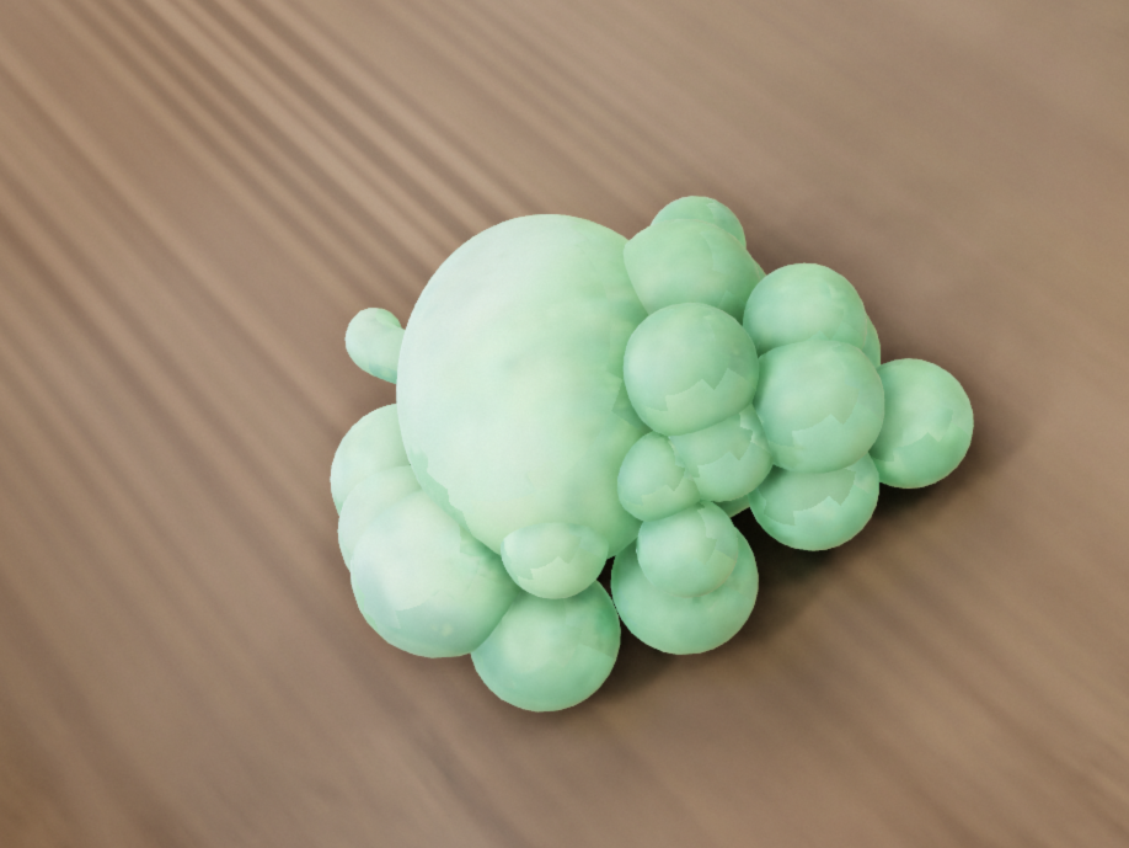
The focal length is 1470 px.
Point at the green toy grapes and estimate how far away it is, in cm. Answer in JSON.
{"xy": [646, 396], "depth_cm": 16.2}
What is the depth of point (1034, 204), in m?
0.193
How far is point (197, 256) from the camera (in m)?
0.237
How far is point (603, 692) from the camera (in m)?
0.188
